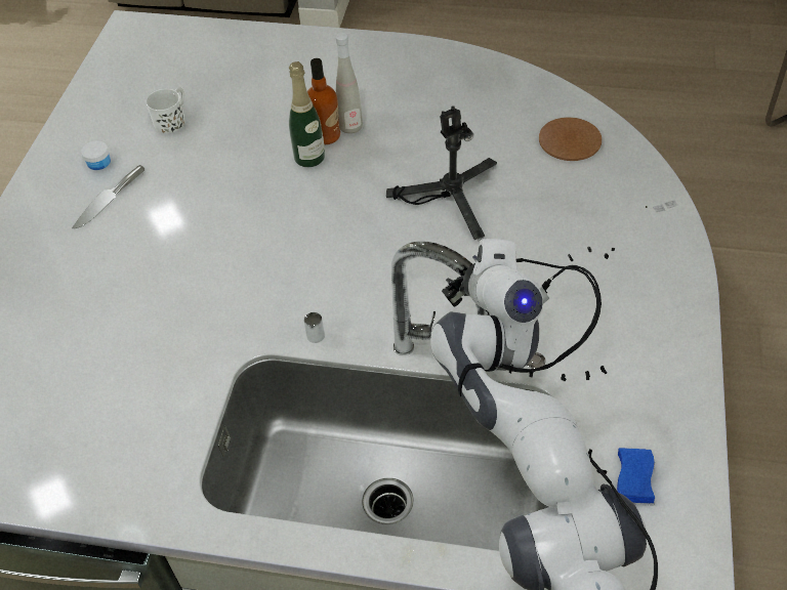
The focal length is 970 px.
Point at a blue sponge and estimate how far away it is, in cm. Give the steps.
Position in the image: (641, 489)
Edges: (635, 448), (635, 502)
Apparent size = 502 - 448 = 54 px
Actual size ≈ 11.7 cm
Distance = focal length × actual size / apparent size = 970 × 11.7 / 54 = 210.2 cm
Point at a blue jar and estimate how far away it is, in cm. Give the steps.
Position in the image: (99, 152)
Edges: (90, 142), (103, 168)
Apparent size = √((103 - 90)² + (168 - 142)²) = 29 px
Actual size ≈ 8.3 cm
Distance = focal length × actual size / apparent size = 970 × 8.3 / 29 = 277.6 cm
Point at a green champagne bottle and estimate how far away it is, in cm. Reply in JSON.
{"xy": [308, 131], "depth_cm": 255.7}
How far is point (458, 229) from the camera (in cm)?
248.2
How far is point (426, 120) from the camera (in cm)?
276.2
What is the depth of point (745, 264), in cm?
357.9
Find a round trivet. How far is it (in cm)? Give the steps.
Position in the image: (558, 143)
Edges: (539, 138), (601, 138)
Apparent size = 601 - 539 = 62 px
Actual size ≈ 17.1 cm
Distance = focal length × actual size / apparent size = 970 × 17.1 / 62 = 267.5 cm
